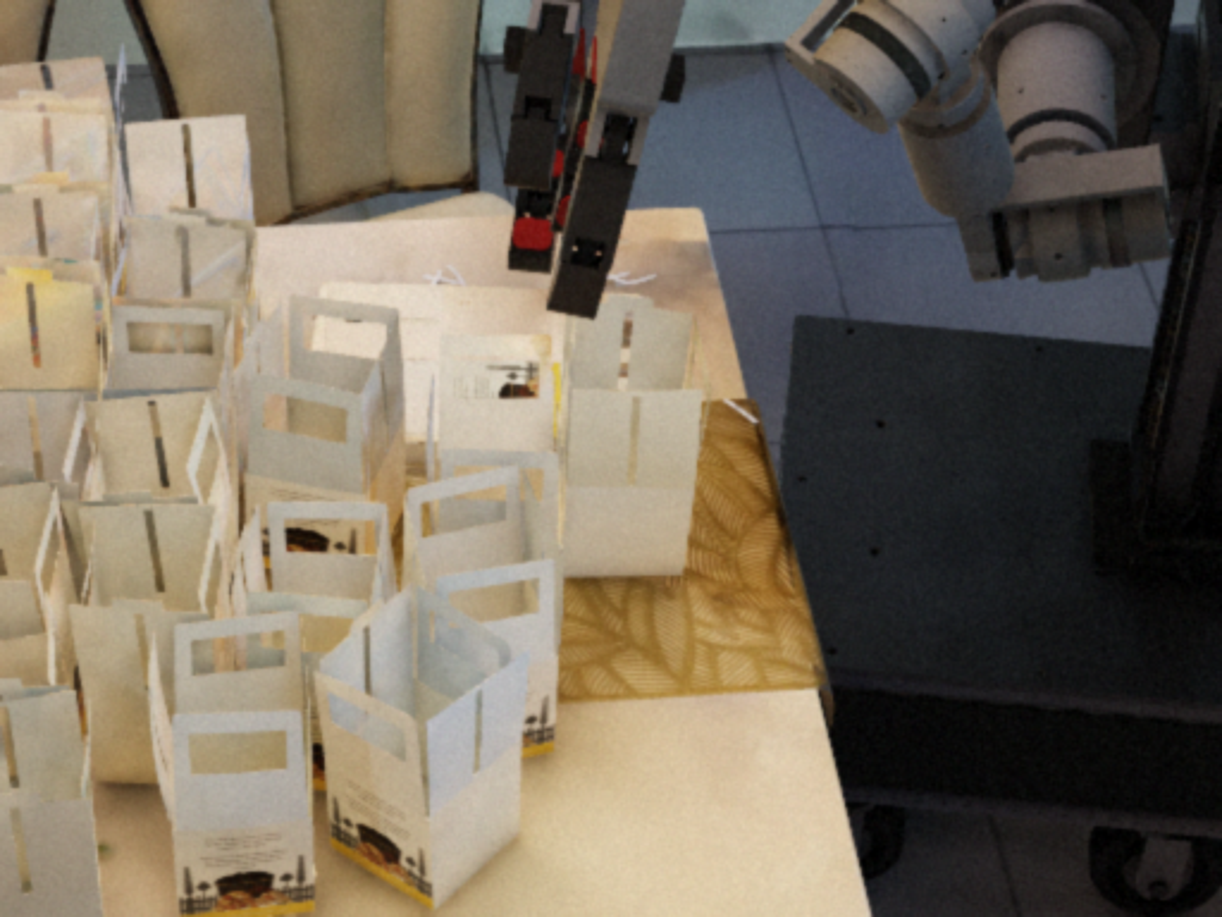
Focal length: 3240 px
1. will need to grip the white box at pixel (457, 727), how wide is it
Approx. 0.15 m.
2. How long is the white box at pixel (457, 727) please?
Approx. 0.23 m.
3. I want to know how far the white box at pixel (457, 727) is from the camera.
Approx. 2.30 m.
